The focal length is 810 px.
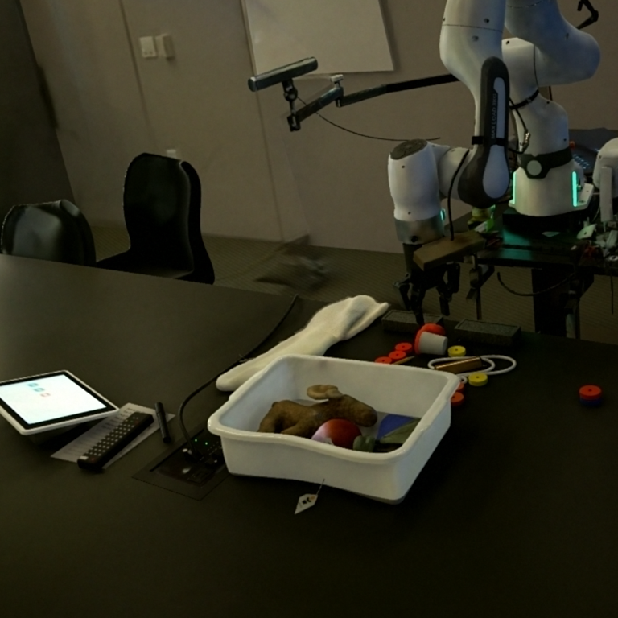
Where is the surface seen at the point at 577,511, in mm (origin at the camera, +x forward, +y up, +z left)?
(1160, -286, -380)

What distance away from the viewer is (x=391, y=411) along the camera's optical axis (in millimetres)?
1448

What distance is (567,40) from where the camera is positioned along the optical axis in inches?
65.30

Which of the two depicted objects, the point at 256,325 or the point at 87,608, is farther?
the point at 256,325

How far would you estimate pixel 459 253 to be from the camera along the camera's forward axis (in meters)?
1.46

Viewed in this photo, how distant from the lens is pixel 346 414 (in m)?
1.41

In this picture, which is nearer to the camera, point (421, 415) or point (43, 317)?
point (421, 415)

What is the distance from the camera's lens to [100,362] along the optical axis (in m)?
1.87

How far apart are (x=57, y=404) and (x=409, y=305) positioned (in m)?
0.70

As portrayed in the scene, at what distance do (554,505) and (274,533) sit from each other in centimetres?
40.8

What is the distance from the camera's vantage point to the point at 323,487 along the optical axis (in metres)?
1.31

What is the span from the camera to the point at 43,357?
1.94 metres

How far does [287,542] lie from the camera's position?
1.20m

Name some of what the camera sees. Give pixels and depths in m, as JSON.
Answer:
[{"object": "white cloth", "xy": [342, 318], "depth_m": 1.794}, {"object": "white equipment", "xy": [612, 184], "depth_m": 1.654}, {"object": "tablet", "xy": [40, 412], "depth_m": 1.547}, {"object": "remote", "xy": [135, 421], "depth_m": 1.553}]

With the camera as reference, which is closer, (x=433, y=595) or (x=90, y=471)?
(x=433, y=595)

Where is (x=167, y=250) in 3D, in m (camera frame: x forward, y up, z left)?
(3.374, 0.242, 0.584)

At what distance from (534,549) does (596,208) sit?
3.550 feet

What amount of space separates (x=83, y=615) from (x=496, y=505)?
59.9 centimetres
